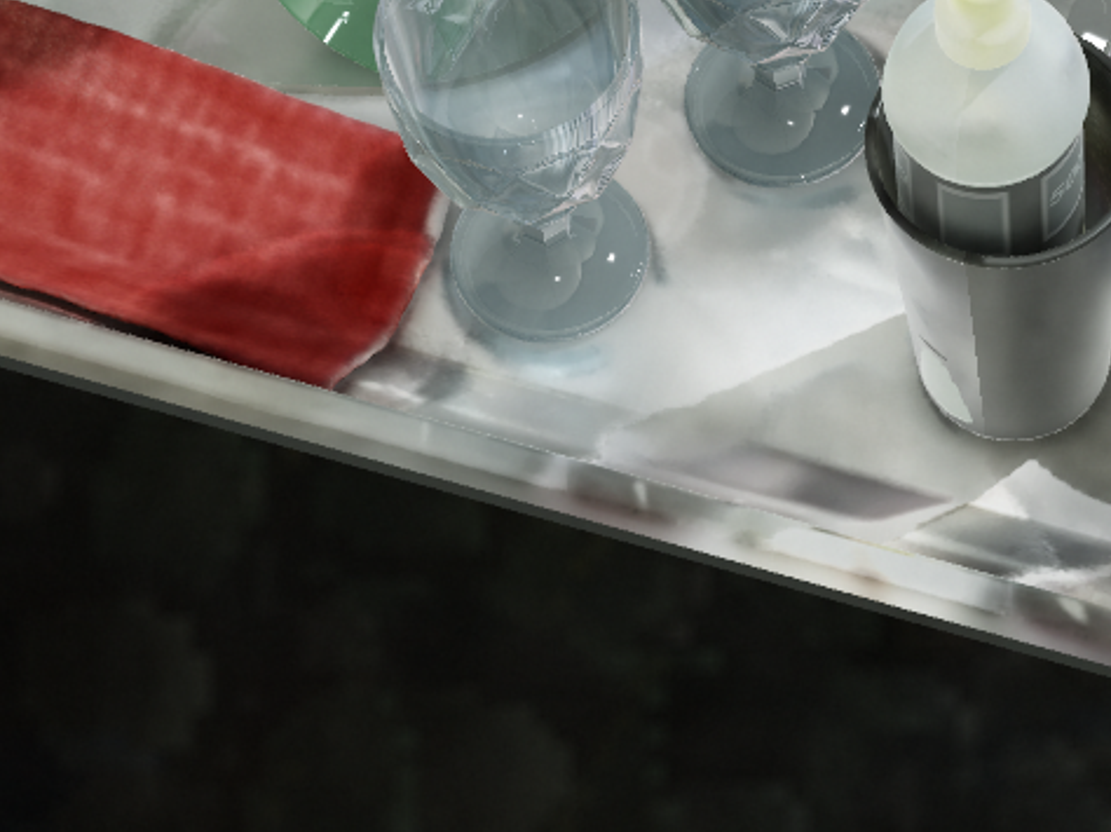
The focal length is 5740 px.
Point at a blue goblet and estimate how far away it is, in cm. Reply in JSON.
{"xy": [458, 62], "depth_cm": 177.6}
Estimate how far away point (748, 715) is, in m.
2.687
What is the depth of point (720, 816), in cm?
266.4
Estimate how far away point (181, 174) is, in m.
1.861
